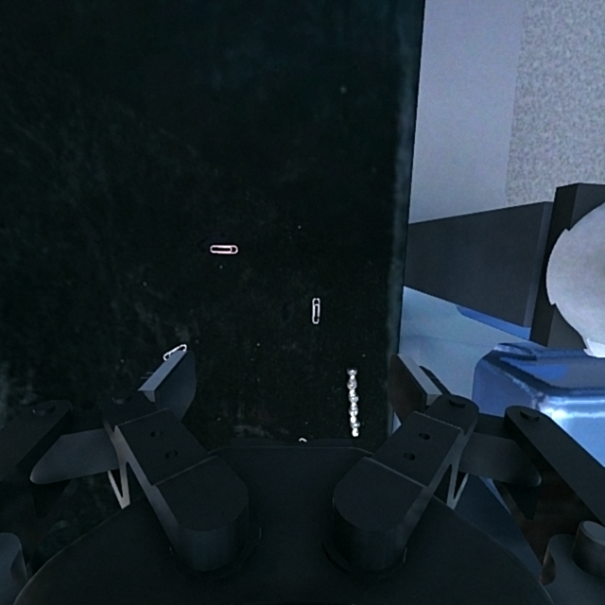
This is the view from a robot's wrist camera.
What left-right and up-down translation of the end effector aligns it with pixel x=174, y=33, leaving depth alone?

Left 0.110 m; up 0.234 m

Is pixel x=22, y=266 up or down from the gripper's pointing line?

Up

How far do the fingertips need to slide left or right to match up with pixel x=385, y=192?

Right 0.095 m

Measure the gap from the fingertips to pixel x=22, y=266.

0.340 m

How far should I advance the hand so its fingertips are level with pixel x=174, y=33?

0.220 m

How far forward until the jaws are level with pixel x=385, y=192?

0.218 m

